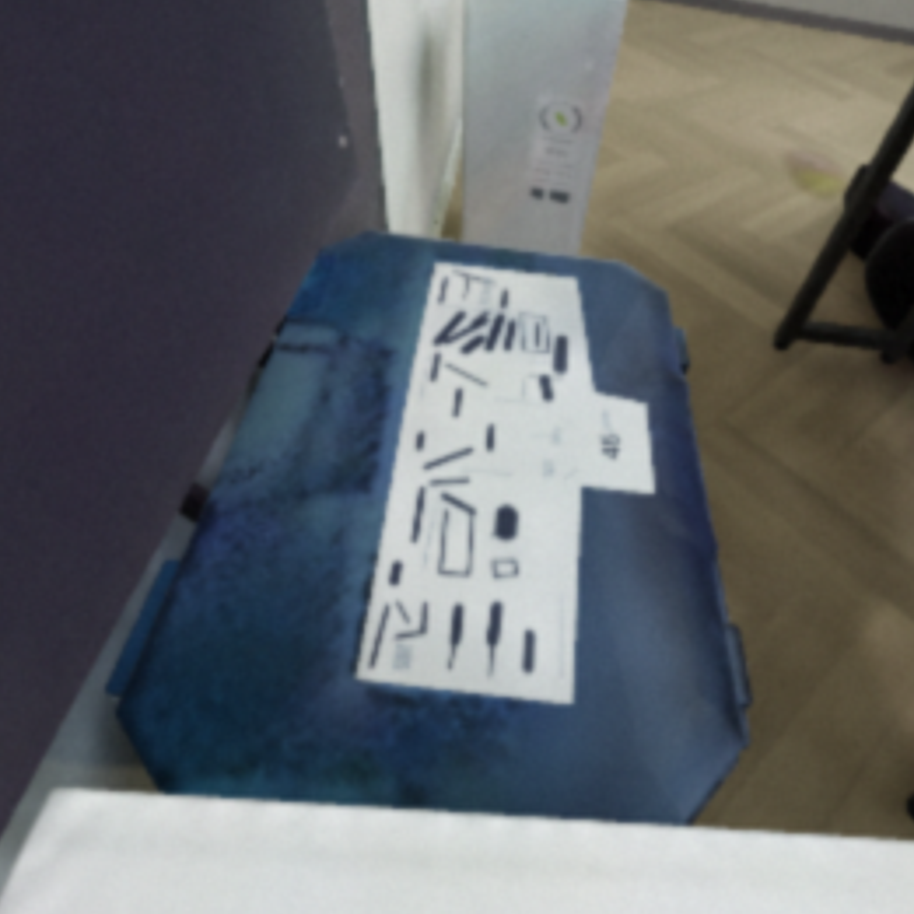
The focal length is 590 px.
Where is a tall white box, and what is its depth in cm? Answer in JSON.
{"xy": [513, 33], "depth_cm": 81.0}
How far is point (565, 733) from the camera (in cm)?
23.9
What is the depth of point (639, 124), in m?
1.708
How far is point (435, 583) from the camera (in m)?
0.271
